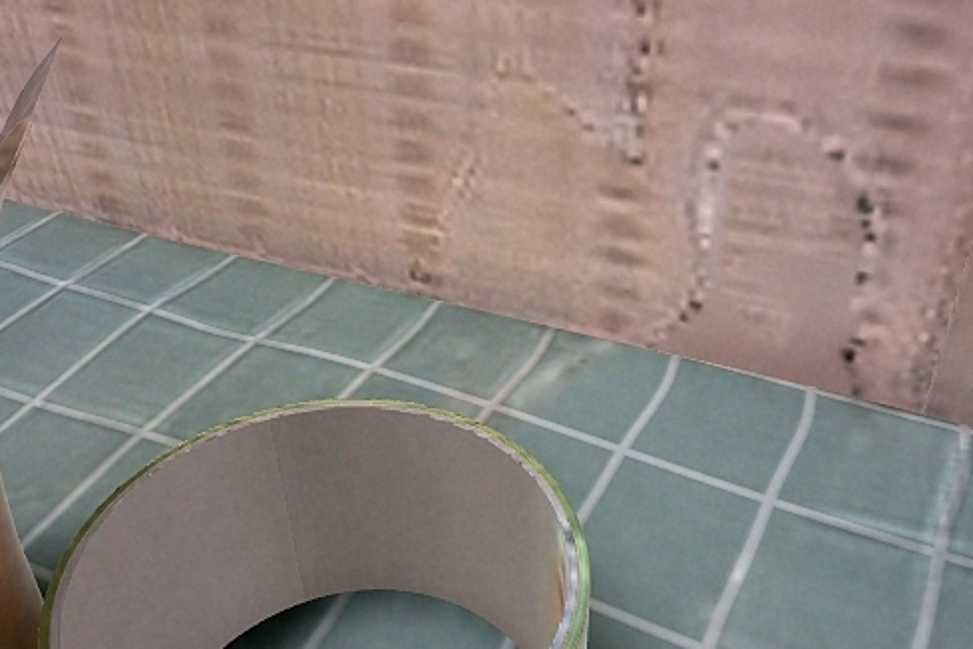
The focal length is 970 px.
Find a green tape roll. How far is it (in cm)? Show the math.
Location: (110, 622)
Opposite edges: (61, 557), (588, 557)
Size in the image = 588 - 61 = 527 px
Physical size ≈ 8.4 cm
Distance from the camera = focal length × physical size / size in the image = 970 × 8.4 / 527 = 15.5 cm
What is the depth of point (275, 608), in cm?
20.9
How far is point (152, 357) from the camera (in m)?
0.28
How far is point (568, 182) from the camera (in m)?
0.28
